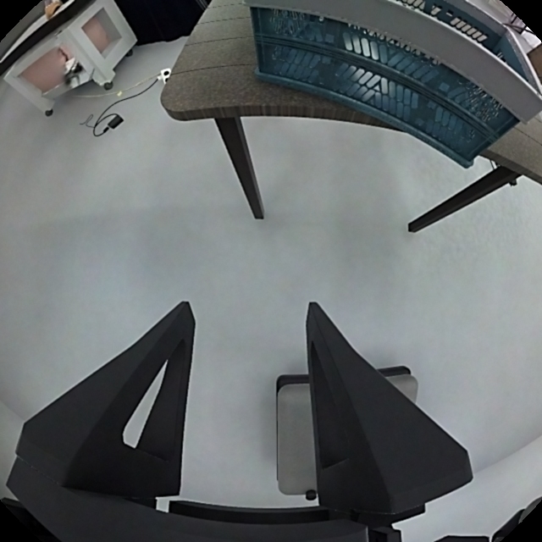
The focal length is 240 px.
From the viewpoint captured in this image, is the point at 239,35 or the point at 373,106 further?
the point at 239,35

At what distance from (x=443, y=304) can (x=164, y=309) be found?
1.14 meters

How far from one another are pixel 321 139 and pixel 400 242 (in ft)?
1.80

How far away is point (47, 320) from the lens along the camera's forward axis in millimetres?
939

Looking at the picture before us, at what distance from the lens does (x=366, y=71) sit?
6.96 inches

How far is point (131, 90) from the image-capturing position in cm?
105.1

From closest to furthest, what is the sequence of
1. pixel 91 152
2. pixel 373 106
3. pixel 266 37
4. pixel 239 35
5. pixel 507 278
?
pixel 266 37, pixel 373 106, pixel 239 35, pixel 507 278, pixel 91 152

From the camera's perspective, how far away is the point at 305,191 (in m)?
0.92

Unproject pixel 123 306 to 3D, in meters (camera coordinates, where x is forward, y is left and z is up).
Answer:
(0.916, 0.638, -0.155)

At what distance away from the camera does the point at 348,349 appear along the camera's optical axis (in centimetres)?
6.2

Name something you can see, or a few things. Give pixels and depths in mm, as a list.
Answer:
- blue crate (362, 56): 160 mm

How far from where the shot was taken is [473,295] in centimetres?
82.9

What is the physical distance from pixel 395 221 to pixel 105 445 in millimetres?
1030

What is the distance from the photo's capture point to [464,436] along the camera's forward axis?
75.6 cm

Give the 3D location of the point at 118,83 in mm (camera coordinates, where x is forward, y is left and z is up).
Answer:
(1075, 1034, 1269)

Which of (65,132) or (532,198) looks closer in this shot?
(532,198)

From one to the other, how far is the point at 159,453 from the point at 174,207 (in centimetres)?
100.5

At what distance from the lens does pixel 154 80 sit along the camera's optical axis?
104.4 cm
